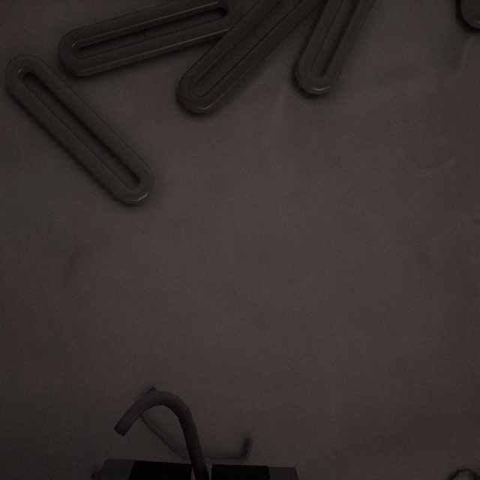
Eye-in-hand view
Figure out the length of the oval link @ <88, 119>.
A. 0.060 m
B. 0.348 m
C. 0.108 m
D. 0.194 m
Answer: A. 0.060 m
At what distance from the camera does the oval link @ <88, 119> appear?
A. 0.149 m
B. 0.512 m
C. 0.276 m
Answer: A. 0.149 m
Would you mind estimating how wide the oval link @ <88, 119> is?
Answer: 0.014 m
